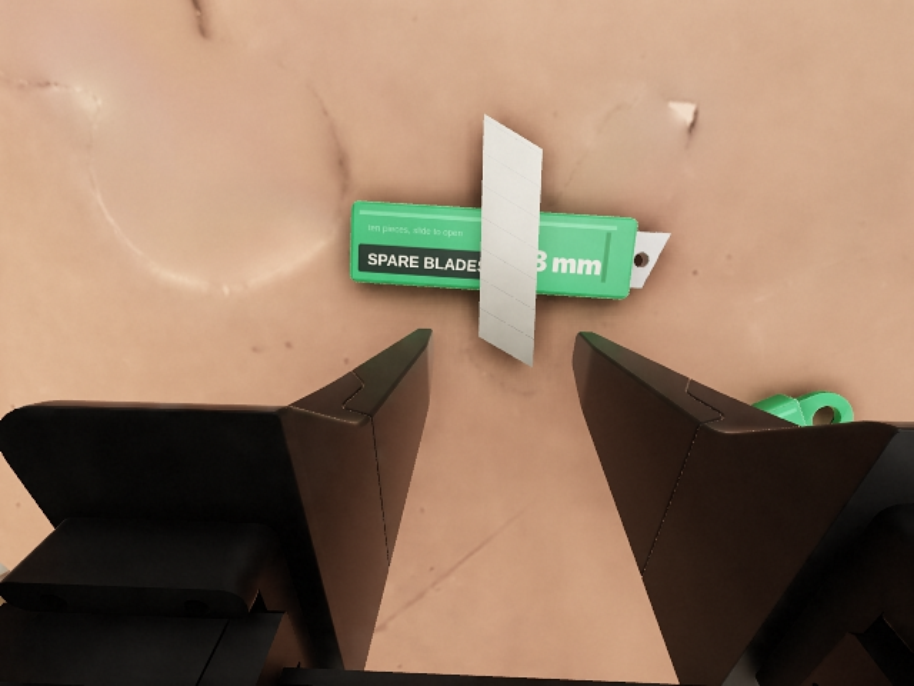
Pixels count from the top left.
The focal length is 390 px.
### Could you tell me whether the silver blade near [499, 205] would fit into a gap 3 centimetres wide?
Yep

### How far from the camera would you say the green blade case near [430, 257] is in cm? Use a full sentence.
The green blade case near [430, 257] lies at roughly 12.8 centimetres from the camera.

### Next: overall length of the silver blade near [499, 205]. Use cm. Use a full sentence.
The physical length of the silver blade near [499, 205] comes to roughly 6.7 centimetres.

